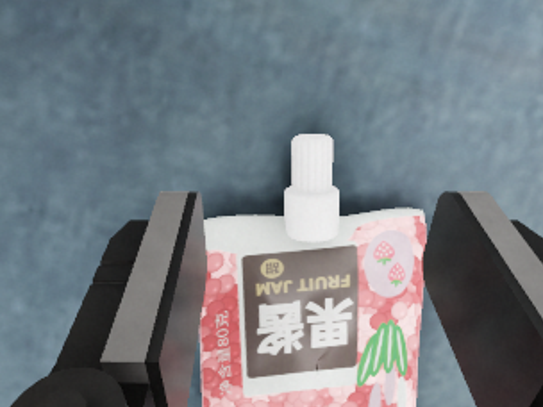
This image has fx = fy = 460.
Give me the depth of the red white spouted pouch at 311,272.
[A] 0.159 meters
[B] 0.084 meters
[A] 0.159 meters
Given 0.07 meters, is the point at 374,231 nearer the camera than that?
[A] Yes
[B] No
[B] No
